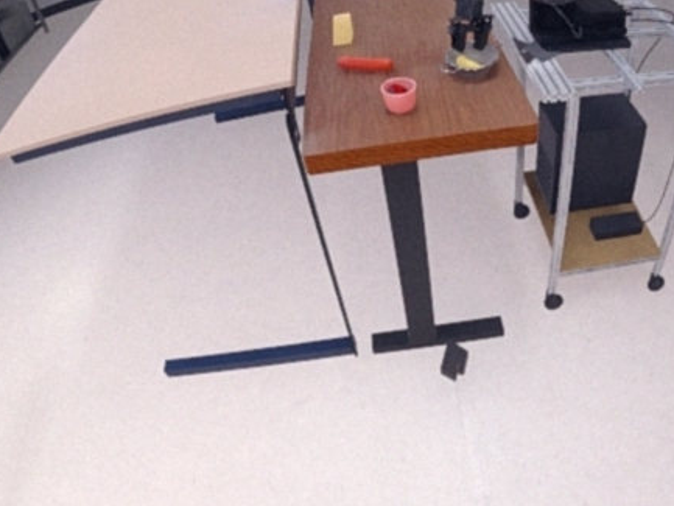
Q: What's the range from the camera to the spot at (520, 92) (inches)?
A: 37.0
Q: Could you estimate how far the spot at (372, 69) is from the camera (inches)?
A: 41.8
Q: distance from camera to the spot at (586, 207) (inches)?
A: 57.1
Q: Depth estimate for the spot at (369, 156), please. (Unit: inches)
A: 36.2
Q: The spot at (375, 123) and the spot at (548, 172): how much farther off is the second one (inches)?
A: 18.3
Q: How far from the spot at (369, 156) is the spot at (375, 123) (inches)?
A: 2.7
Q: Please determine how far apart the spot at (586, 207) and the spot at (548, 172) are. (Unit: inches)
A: 6.2
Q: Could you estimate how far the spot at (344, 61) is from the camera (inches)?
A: 42.5
